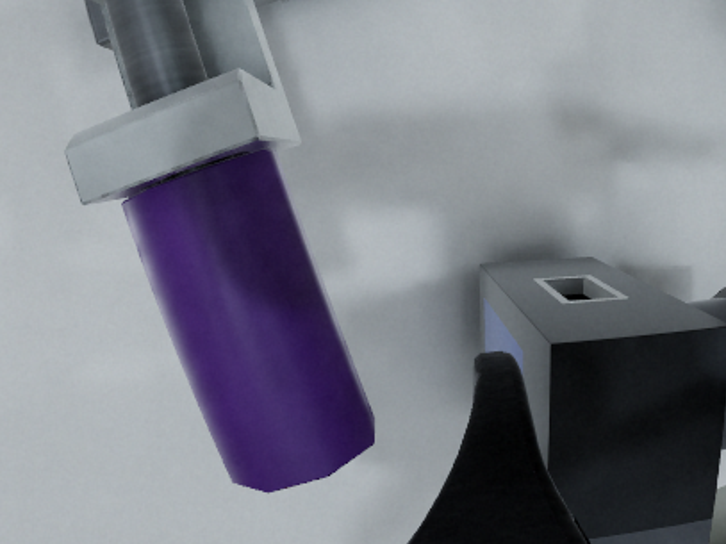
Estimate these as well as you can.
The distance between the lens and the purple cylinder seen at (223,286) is 6.3 centimetres.
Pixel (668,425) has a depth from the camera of 11.4 centimetres.
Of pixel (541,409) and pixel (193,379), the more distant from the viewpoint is pixel (541,409).
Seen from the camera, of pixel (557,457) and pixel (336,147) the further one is pixel (336,147).
